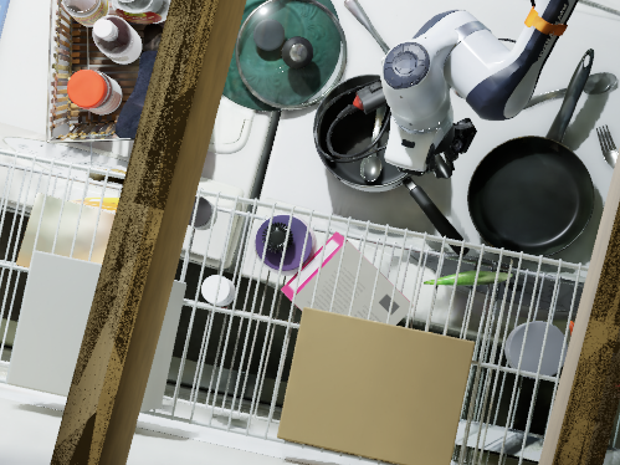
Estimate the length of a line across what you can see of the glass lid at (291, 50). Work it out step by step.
Real size: about 19.0 cm
Opposite edges: (250, 92), (331, 11)
Apparent size = sqrt((331 - 250)^2 + (92 - 11)^2) = 115 px
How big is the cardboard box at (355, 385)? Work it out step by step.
Real size: about 22.0 cm
Opposite edges: (289, 372), (461, 408)
Apparent size = sqrt((461 - 289)^2 + (408 - 372)^2) = 176 px
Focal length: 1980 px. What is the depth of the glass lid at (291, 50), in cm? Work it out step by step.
Depth = focal length * real size / apparent size = 1980 * 19.0 / 115 = 327.1 cm
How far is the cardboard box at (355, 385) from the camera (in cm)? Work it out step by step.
Depth = focal length * real size / apparent size = 1980 * 22.0 / 176 = 247.5 cm
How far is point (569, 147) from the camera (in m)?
3.270
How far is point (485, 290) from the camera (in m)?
3.146
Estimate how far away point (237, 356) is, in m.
4.238
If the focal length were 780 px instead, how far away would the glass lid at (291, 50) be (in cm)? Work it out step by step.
Depth = focal length * real size / apparent size = 780 * 19.0 / 115 = 128.9 cm
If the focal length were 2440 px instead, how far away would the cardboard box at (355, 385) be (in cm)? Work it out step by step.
Depth = focal length * real size / apparent size = 2440 * 22.0 / 176 = 305.0 cm
